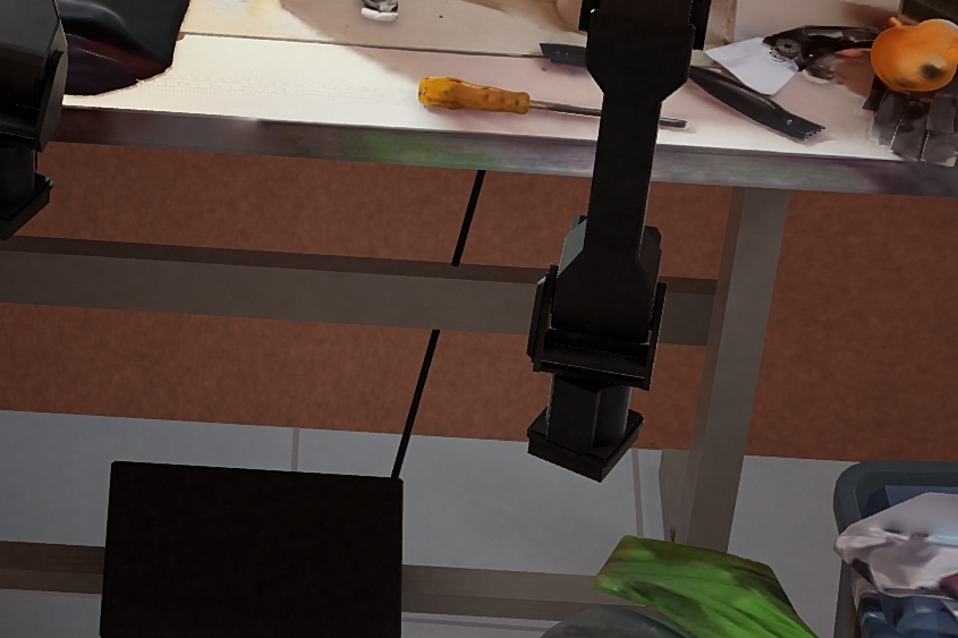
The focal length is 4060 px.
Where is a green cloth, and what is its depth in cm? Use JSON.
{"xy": [745, 598], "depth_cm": 351.5}
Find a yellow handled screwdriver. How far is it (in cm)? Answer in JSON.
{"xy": [458, 92], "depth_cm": 321.9}
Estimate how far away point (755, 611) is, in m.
3.511
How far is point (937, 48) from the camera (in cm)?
326.9
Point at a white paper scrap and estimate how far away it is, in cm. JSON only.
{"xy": [731, 58], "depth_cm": 331.7}
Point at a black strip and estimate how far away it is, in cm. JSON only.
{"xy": [701, 76], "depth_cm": 327.9}
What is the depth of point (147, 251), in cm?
375.1
